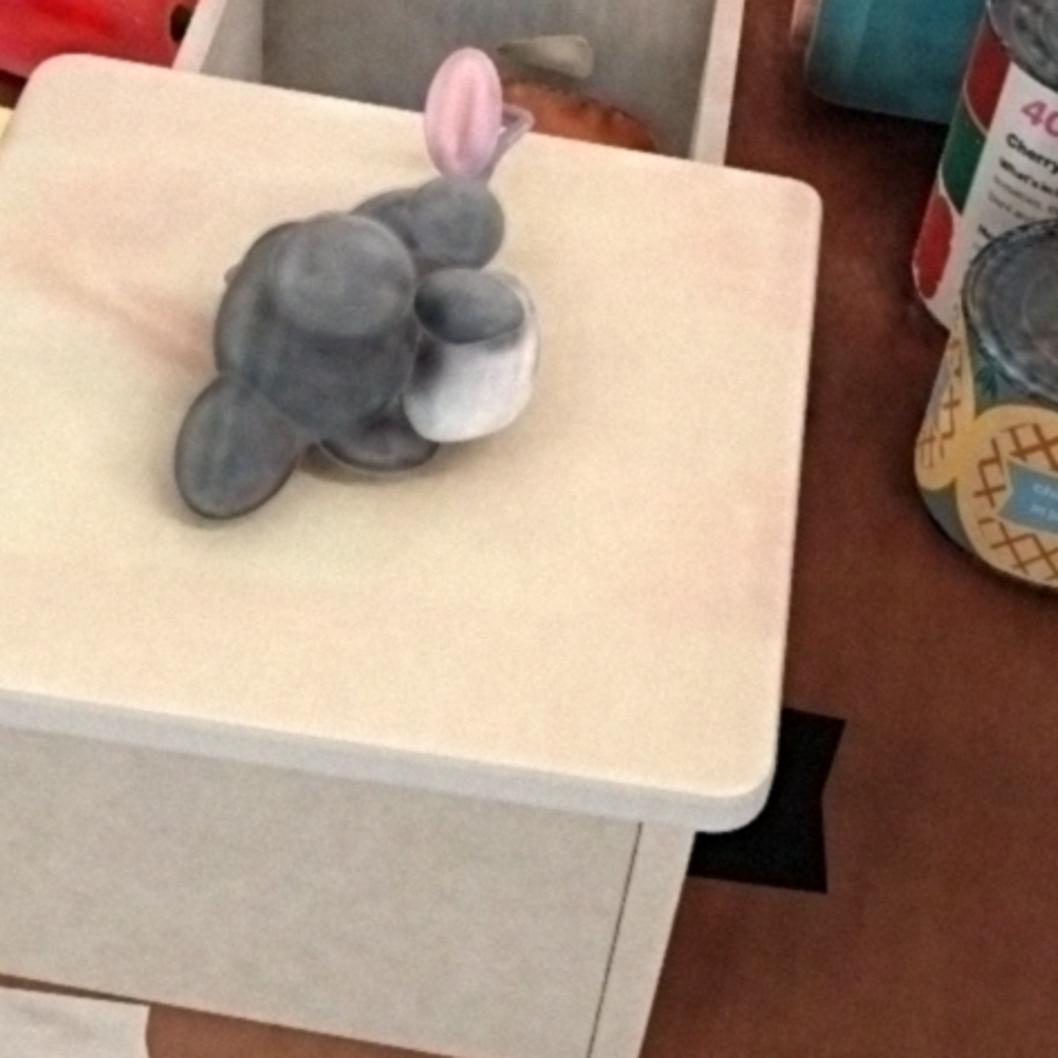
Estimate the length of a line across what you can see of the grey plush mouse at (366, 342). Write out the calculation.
True span ~ 7.2 cm
Edge pixels: (184, 511), (508, 213)
Span in the image = sqrt((508 - 184)**2 + (511 - 213)**2) = 440 px
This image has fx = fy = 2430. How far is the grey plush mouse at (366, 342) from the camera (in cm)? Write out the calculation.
Depth = focal length * true span / span in the image = 2430 * 7.2 / 440 = 39.8 cm
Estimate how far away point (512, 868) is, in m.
0.398
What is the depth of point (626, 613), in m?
0.386
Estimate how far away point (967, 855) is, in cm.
48.8
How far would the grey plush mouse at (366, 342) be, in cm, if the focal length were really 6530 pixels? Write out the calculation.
Depth = focal length * true span / span in the image = 6530 * 7.2 / 440 = 106.9 cm
